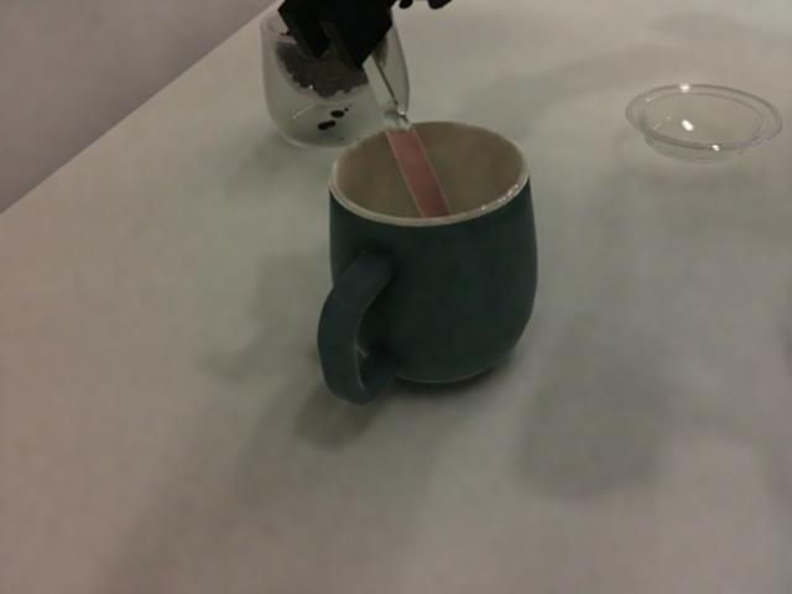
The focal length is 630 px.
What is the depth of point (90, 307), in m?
0.340
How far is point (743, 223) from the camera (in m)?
0.347
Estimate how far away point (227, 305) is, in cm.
33.2
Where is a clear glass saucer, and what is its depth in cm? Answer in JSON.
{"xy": [699, 137], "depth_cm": 41.6}
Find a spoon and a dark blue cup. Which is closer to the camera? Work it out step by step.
Spoon: at (427, 203), depth ≈ 25.5 cm
Dark blue cup: at (486, 248), depth ≈ 22.7 cm
Compare the depths: 22.7 < 25.5
Closer: dark blue cup
